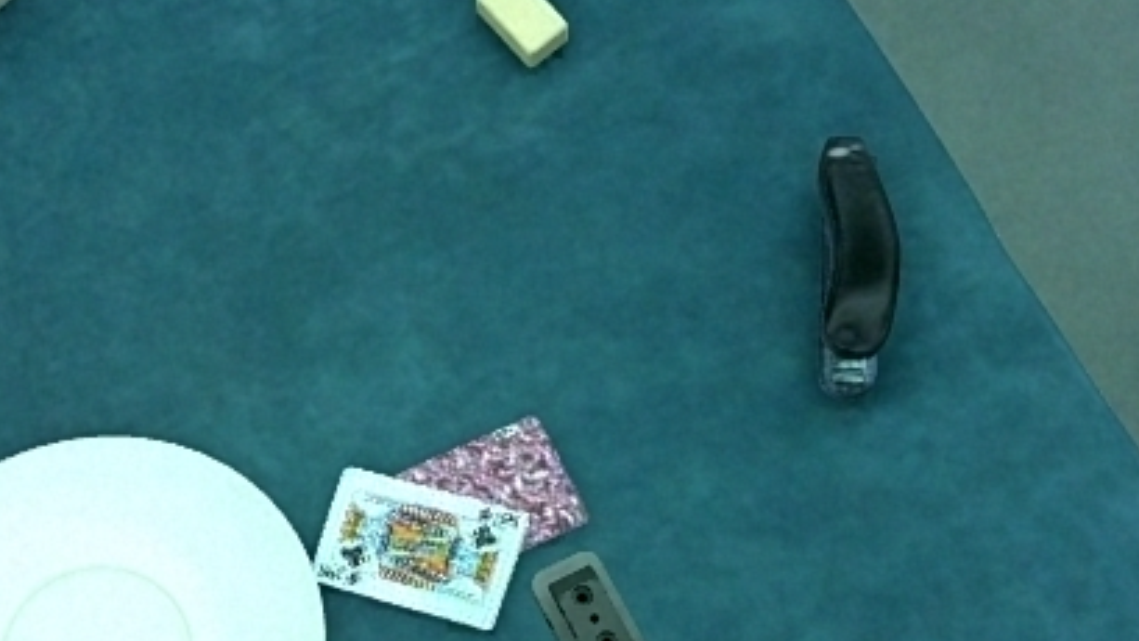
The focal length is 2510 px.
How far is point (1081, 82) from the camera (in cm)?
195.6
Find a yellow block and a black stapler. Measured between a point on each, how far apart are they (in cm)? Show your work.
Yellow block: at (541, 37), depth ≈ 116.9 cm
Black stapler: at (859, 324), depth ≈ 107.2 cm
Offset in the image plane ≈ 19.5 cm
Depth offset = 116.9 - 107.2 = 9.7 cm
Distance = sqrt(offset in the image plane^2 + depth offset^2) = sqrt(19.5^2 + 9.7^2) = 21.8 cm
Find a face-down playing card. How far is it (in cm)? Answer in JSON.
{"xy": [508, 475], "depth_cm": 111.5}
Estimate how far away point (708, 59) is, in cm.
117.5
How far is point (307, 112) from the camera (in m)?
1.19
